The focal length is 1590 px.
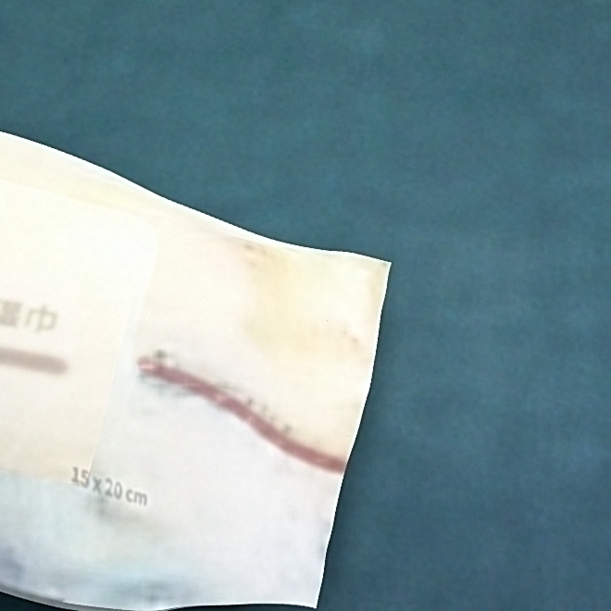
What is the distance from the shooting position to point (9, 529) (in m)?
0.32

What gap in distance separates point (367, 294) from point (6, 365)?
0.09 metres

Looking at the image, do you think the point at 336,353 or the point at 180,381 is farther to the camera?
the point at 336,353

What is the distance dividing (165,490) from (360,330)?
61 millimetres

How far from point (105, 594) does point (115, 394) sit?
4.1 cm

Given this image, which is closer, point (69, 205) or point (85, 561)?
point (85, 561)

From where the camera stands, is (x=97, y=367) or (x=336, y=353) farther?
(x=336, y=353)

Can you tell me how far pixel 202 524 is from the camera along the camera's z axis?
0.33m

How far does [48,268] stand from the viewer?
1.111 ft

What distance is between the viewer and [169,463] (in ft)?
1.08

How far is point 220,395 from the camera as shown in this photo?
0.34m

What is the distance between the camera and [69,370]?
1.077ft

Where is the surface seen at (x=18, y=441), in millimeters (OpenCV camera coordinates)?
(-58, 27, 320)

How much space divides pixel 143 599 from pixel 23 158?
104 millimetres

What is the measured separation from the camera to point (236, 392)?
33.7 centimetres

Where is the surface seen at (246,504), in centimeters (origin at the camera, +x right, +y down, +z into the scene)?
(-1.2, 4.2, 33.4)

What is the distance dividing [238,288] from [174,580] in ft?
0.21

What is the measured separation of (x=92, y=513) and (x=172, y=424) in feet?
0.08

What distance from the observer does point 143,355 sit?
1.090 ft

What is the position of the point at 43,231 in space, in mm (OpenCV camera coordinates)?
(-57, -16, 343)

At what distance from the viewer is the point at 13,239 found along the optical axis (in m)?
0.34
